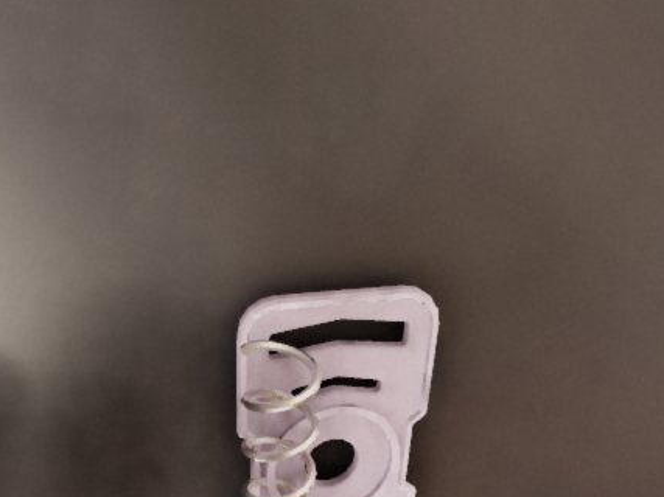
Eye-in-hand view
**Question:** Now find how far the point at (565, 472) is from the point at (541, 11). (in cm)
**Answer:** 8.9

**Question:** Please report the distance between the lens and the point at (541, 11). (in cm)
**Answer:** 10.5

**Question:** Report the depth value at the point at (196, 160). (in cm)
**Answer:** 9.2

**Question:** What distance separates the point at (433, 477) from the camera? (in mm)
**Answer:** 125

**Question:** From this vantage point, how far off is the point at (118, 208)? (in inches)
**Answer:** 3.5

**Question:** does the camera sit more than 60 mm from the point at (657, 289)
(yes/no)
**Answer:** yes

